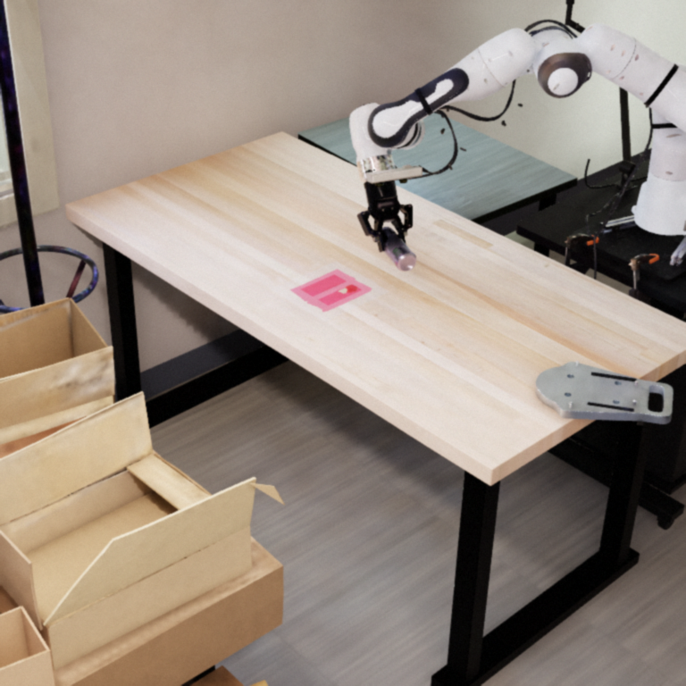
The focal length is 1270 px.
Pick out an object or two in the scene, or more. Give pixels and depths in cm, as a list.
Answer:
- film sheet (305, 288): 303.7 cm
- coat stand (20, 165): 293.7 cm

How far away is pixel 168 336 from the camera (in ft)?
12.66

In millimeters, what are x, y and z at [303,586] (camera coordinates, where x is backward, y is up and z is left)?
(-3233, -621, 101)

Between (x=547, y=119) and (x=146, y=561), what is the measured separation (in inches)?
128.28

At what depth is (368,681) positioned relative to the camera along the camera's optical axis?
9.750ft

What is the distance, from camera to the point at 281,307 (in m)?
2.96

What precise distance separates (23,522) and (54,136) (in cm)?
152.5

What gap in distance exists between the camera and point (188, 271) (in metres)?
3.10

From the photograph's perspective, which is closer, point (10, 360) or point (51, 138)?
point (10, 360)

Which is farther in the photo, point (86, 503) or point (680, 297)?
point (680, 297)

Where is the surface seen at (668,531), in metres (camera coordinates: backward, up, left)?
(-3.434, -0.512, -0.883)

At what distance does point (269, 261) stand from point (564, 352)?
2.562ft

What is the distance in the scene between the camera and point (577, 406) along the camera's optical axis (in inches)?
103.13

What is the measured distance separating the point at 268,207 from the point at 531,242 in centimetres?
167.5

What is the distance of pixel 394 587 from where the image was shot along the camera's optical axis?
3236 mm

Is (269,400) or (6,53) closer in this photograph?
(6,53)

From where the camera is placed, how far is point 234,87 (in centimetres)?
362.0

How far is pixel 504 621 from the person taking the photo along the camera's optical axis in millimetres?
3144
